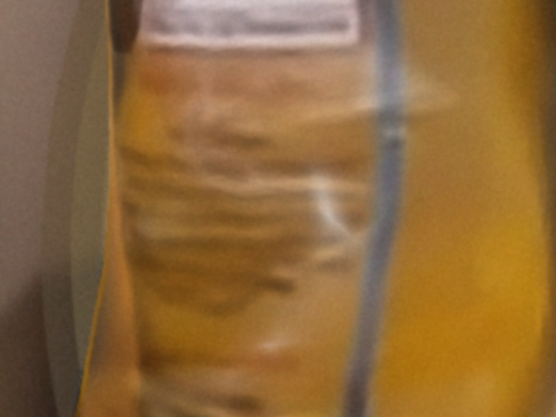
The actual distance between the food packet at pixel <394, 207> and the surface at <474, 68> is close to 2.5 cm.
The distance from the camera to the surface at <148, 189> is 13.7 cm.
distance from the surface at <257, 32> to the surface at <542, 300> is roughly 6.8 cm
